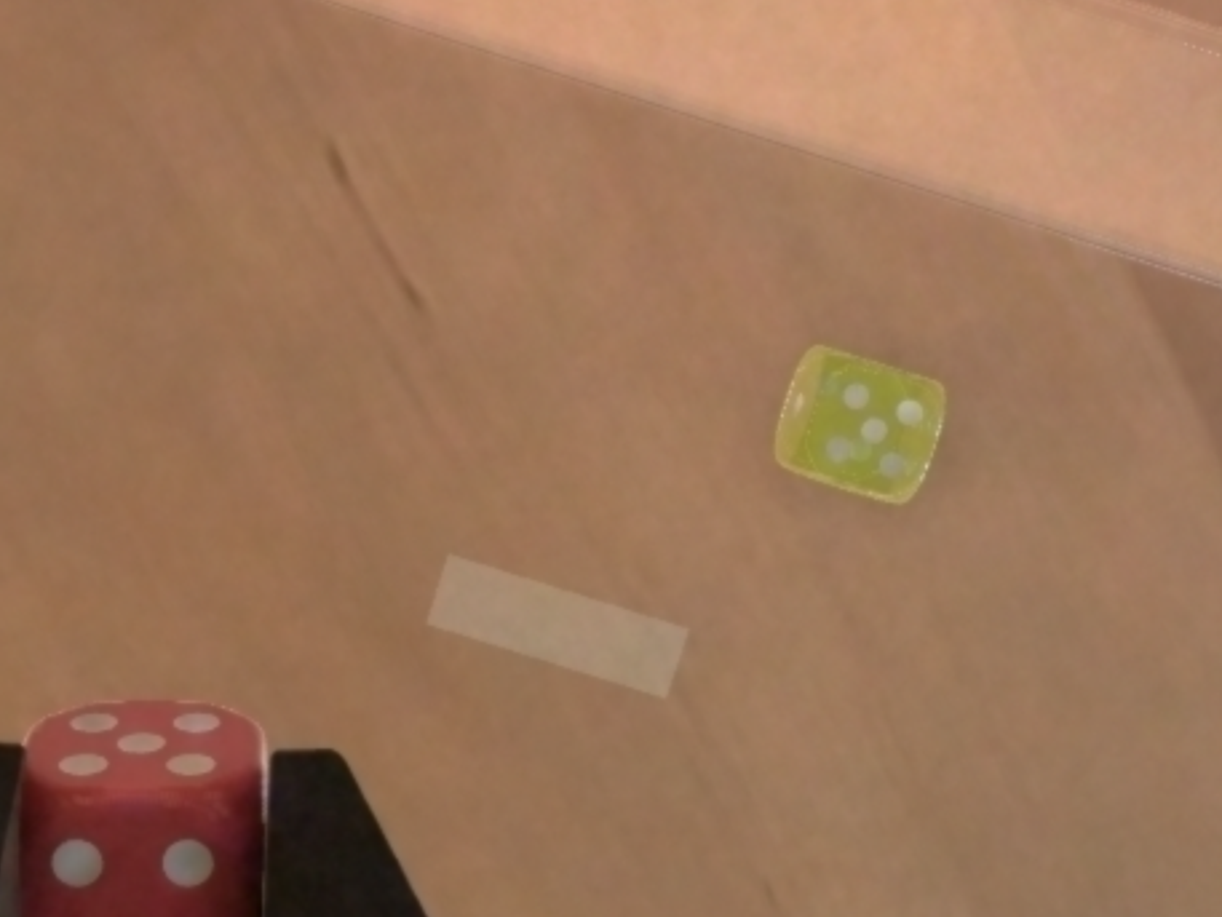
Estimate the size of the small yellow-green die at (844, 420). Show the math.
True size ~ 1.8 cm
Endpoints: (784, 401), (934, 449)
Size in pixels = sqrt((934 - 784)**2 + (449 - 401)**2) = 157 px
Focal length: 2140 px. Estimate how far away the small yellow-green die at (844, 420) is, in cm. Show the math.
Depth = focal length * true size / size in pixels = 2140 * 1.8 / 157 = 24.5 cm
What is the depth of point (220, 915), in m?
0.116
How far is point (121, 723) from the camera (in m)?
0.124
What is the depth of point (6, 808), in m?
0.112
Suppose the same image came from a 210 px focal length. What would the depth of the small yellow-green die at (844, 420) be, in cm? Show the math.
Depth = focal length * true size / size in pixels = 210 * 1.8 / 157 = 2.4 cm
